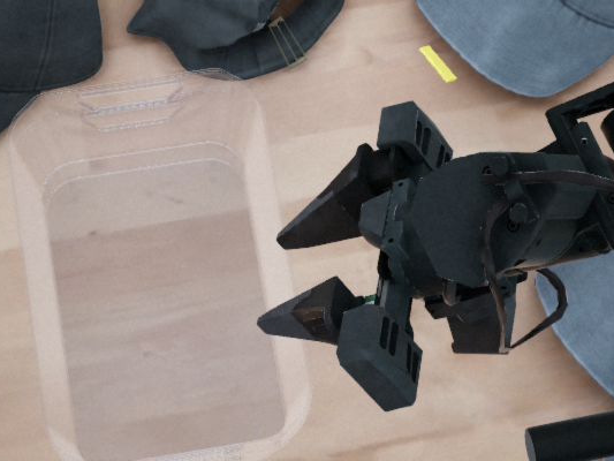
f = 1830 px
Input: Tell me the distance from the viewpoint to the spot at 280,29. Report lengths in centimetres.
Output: 134 cm
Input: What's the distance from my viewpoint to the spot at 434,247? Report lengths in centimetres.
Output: 88 cm
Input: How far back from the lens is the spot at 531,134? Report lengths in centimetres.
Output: 134 cm
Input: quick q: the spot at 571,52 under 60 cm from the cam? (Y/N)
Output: N
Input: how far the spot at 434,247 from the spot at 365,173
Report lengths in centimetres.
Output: 15 cm
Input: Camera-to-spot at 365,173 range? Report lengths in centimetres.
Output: 102 cm
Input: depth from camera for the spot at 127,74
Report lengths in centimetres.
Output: 134 cm
